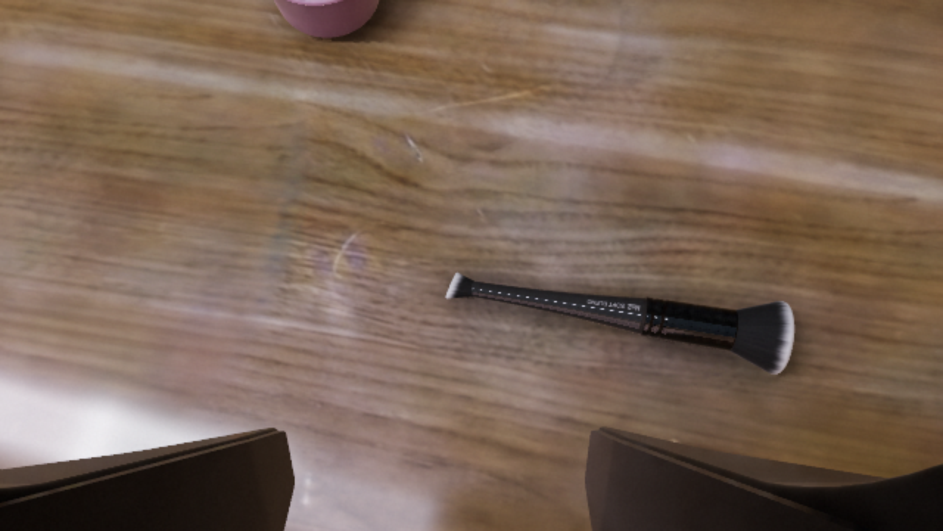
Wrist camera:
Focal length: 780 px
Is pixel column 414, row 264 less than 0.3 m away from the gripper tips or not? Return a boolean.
true
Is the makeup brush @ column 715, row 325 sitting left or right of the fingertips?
right
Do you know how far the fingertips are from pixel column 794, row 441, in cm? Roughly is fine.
27 cm
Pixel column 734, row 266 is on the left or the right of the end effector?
right
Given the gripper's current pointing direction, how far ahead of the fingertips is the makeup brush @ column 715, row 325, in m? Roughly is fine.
0.17 m
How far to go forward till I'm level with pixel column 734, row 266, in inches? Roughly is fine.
8 in
